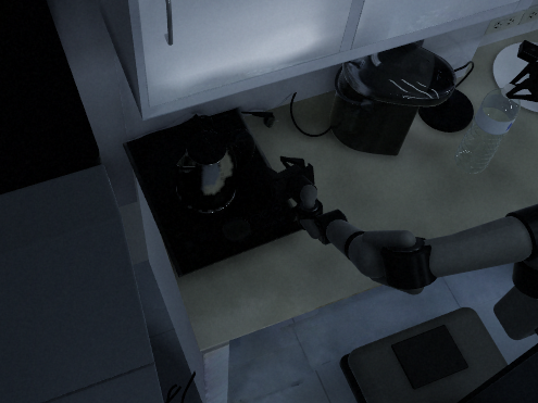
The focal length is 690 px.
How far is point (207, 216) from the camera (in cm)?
176.5
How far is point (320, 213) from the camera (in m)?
1.475
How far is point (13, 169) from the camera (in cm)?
79.1
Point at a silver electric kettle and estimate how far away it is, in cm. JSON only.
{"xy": [204, 178], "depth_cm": 164.1}
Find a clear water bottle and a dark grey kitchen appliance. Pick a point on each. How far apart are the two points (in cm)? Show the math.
Clear water bottle: at (473, 147), depth ≈ 179.9 cm
Dark grey kitchen appliance: at (366, 116), depth ≈ 180.0 cm
Gap across the image ≈ 28.9 cm
Depth gap = 180.0 - 179.9 = 0.1 cm
Straight-line distance = √(gap across the image² + depth gap²) = √(28.9² + 0.1²) = 28.9 cm
